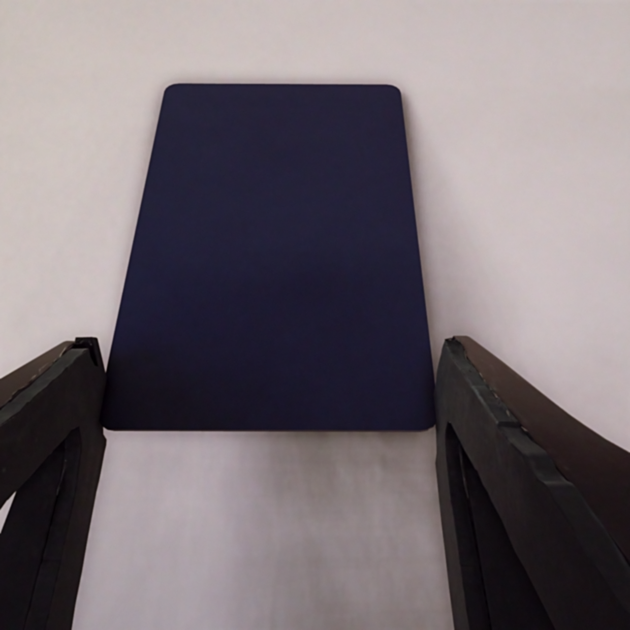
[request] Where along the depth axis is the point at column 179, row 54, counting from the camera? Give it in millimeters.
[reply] Depth: 154 millimeters.
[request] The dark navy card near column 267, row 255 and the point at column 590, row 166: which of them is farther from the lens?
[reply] Probably the point at column 590, row 166.
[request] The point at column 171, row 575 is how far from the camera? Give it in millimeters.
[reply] That's 135 millimeters.
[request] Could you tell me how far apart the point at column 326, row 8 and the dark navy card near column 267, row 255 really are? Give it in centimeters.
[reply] Around 7.2 centimeters, point to point.
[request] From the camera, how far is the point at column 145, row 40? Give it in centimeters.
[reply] 15.5 centimeters, roughly.
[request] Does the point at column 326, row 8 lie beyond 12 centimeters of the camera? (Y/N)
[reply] Y.
